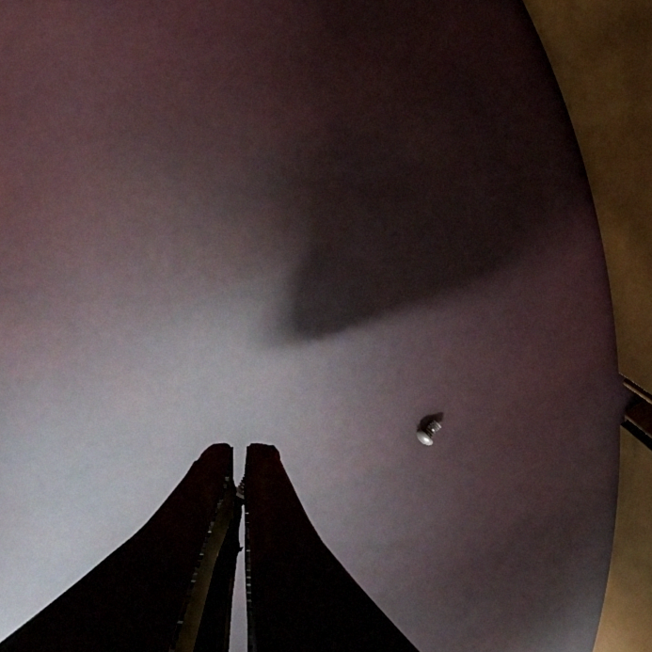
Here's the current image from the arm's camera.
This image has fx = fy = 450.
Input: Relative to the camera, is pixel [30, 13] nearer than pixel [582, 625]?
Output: yes
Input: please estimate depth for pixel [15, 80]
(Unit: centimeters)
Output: approx. 7.6 cm
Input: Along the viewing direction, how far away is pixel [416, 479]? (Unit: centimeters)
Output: approx. 12.3 cm
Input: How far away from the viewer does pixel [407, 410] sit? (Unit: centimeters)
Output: approx. 11.5 cm
